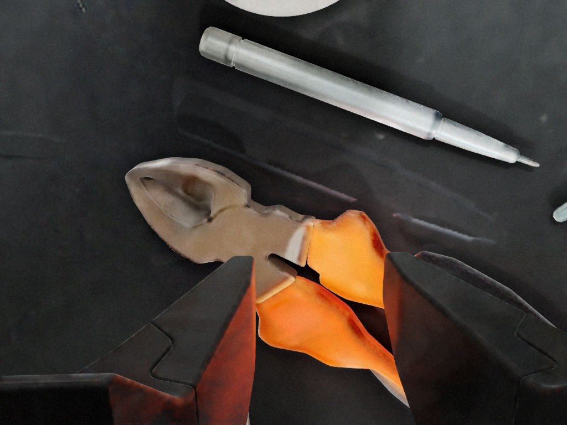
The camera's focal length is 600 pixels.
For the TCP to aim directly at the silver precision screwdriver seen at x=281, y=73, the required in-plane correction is 0.6 cm to the left and 2.8 cm up.
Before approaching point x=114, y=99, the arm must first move 5.6 cm to the left and 1.9 cm up.
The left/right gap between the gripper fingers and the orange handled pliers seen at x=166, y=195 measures 4.0 cm to the left.
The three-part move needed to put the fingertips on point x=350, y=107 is 1.4 cm to the right, 1.9 cm up and 6.8 cm forward.
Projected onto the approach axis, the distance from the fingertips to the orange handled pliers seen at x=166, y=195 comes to 6.7 cm.
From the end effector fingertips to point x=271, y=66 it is 7.7 cm.
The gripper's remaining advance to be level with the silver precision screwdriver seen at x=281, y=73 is 7.0 cm.
